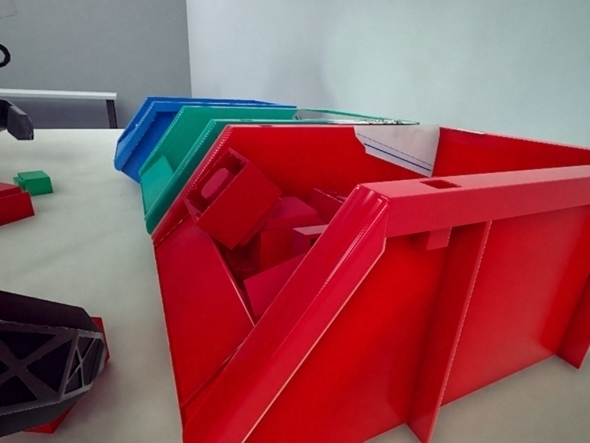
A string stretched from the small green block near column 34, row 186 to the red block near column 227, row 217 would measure 0.264 m.
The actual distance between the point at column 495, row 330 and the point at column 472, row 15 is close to 0.719 m.
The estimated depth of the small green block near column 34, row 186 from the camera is 0.296 m.
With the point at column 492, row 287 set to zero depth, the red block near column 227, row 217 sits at 0.026 m.
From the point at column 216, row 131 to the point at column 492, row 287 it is 0.139 m.
